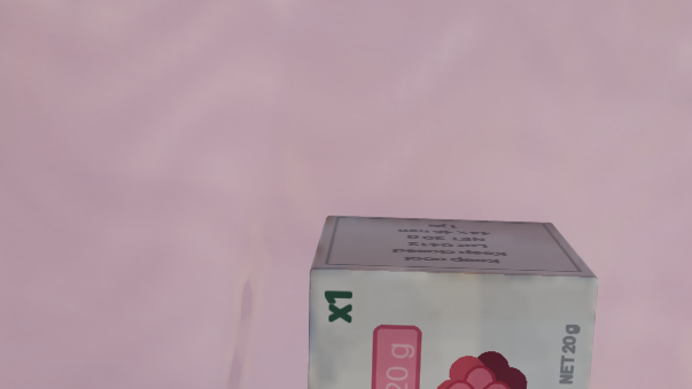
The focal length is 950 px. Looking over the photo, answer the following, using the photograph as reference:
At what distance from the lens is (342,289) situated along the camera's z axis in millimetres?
146

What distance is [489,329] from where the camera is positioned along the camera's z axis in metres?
0.15

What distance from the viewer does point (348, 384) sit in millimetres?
148

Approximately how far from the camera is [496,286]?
0.14m

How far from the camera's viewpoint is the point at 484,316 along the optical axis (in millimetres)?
145

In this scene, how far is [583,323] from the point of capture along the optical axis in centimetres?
14.5

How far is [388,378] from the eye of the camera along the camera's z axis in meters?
0.15

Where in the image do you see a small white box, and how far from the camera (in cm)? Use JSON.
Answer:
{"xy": [487, 306], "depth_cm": 14.5}
